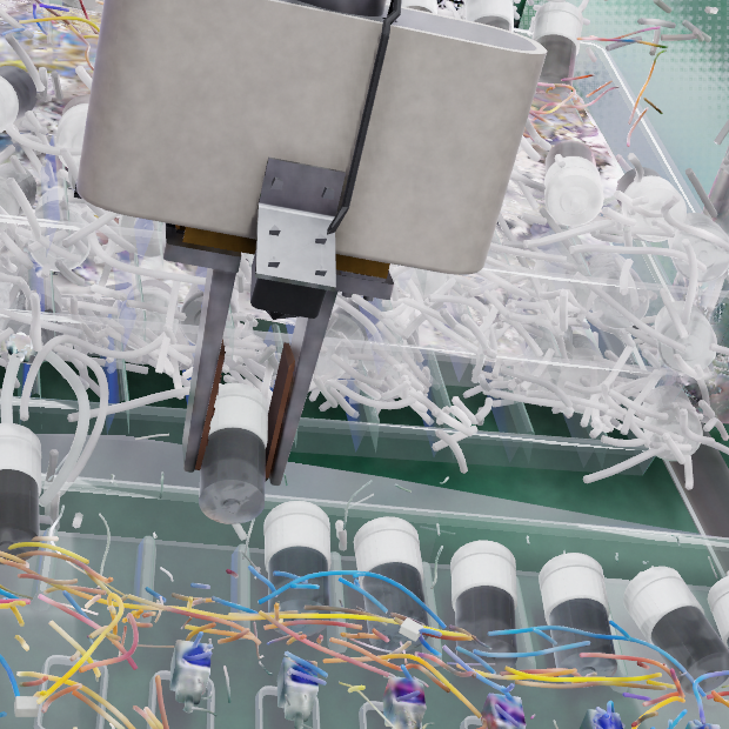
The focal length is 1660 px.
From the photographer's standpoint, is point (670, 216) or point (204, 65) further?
point (670, 216)

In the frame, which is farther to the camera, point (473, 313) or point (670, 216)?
point (473, 313)

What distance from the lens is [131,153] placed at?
0.559 meters

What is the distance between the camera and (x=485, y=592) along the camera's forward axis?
671 millimetres

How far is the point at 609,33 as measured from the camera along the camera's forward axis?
1.364 m

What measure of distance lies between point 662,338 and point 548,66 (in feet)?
0.720

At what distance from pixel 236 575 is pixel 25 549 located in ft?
0.275

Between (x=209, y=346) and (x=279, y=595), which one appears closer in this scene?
(x=209, y=346)

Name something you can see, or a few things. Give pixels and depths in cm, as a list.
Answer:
- cylinder (241, 463): 60.9 cm

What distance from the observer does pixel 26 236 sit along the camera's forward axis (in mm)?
647

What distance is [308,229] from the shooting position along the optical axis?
0.566 meters

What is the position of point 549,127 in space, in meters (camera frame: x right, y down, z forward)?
(0.098, -0.125, 0.877)

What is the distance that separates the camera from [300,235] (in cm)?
56.3

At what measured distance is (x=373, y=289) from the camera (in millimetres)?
593

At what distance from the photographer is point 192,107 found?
555 mm

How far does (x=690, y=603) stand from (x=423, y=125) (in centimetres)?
24.7

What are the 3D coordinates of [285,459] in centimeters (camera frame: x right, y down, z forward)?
(-3.0, 3.5, 62.0)

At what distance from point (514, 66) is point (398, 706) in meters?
0.234
